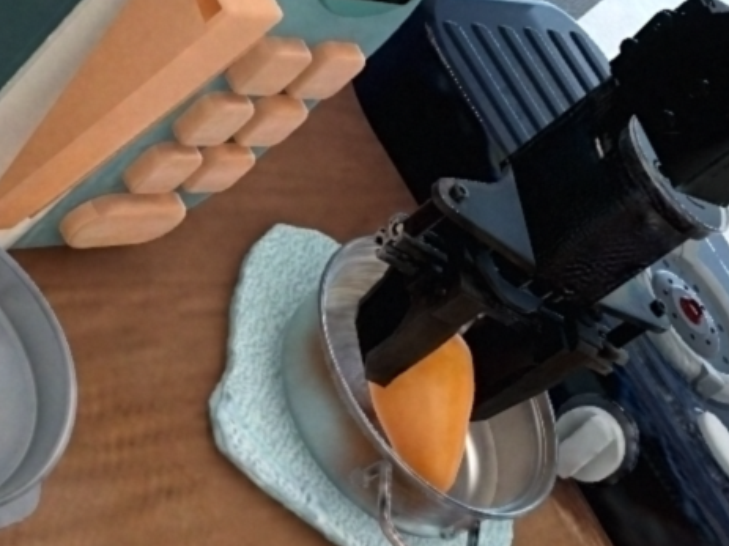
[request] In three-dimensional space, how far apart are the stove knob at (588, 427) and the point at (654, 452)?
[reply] About 0.027 m, straight-line.
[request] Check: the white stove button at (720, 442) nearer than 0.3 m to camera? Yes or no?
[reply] No
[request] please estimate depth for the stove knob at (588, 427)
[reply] The depth is 0.519 m.
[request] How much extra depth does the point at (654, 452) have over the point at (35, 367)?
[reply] Around 0.245 m, I think.
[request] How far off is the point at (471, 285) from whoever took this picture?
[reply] About 0.409 m from the camera.
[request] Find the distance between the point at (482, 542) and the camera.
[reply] About 0.469 m.
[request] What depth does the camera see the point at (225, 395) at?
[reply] Maybe 0.420 m.
